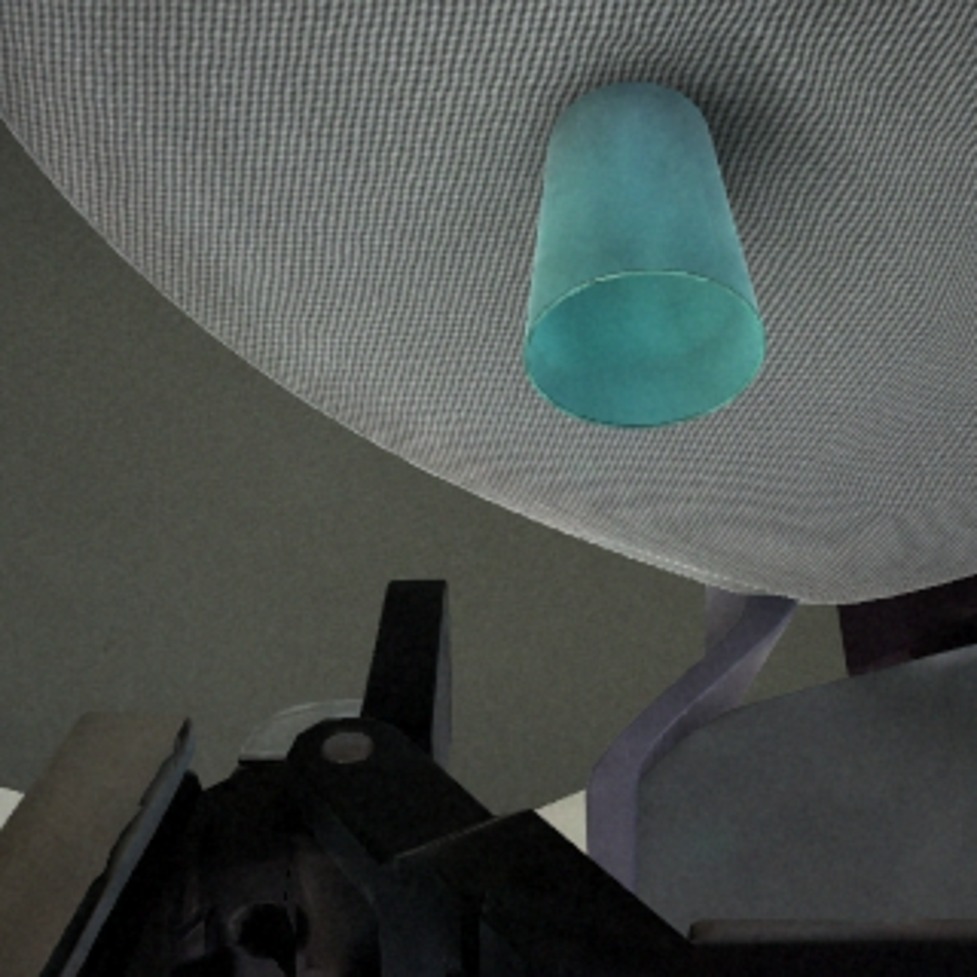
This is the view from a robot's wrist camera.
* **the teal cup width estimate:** 1.7 inches
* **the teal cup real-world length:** 2.9 inches
